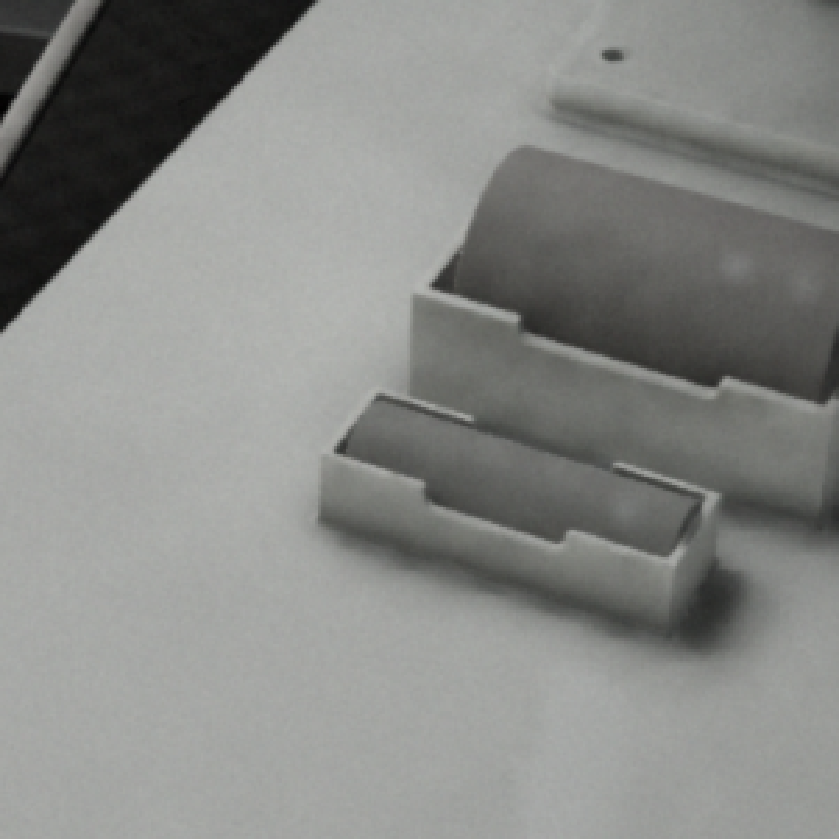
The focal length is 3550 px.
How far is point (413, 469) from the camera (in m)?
0.499
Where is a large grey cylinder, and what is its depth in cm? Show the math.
Location: (734, 305)
Edges: (649, 370), (699, 192)
Size in pixels = √((699 − 649)² + (370 − 192)²) = 185 px
Real size ≈ 2.8 cm
Distance = focal length × real size ÷ size in pixels = 3550 × 2.8 ÷ 185 = 53.7 cm
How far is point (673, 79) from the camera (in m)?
0.590
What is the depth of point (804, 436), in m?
0.502
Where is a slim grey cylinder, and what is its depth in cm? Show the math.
Location: (503, 475)
Edges: (351, 435), (682, 539)
Size in pixels = √((682 − 351)² + (539 − 435)²) = 347 px
Real size ≈ 5.0 cm
Distance = focal length × real size ÷ size in pixels = 3550 × 5.0 ÷ 347 = 51.2 cm
